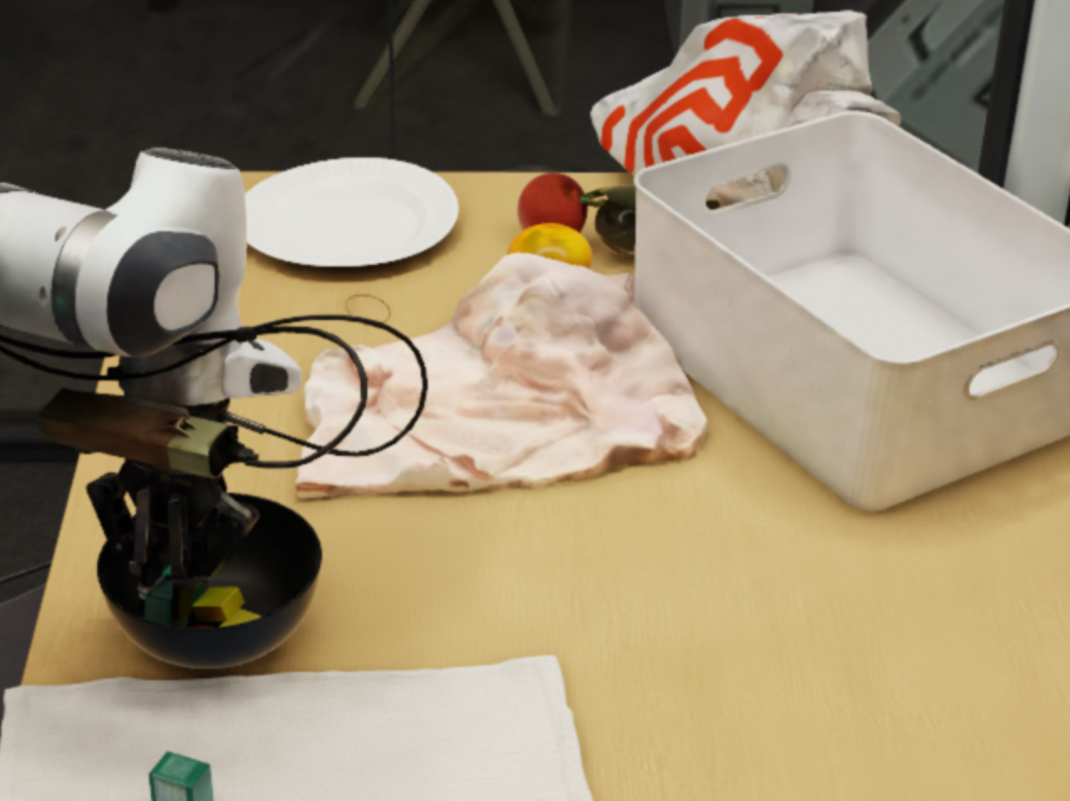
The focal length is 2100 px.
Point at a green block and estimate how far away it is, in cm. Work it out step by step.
Location: (193, 790)
Endpoints: (149, 779), (212, 799)
Span in pixels = √((212 − 149)² + (799 − 779)²) = 66 px
Physical span ≈ 4.8 cm
Distance = focal length × physical span ÷ span in pixels = 2100 × 4.8 ÷ 66 = 152.7 cm
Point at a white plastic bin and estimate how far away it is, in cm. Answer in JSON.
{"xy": [846, 307], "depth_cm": 206.3}
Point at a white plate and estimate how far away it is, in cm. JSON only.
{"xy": [379, 227], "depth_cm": 218.3}
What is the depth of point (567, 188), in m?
2.119
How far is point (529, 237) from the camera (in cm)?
205.5
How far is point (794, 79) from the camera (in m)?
2.088
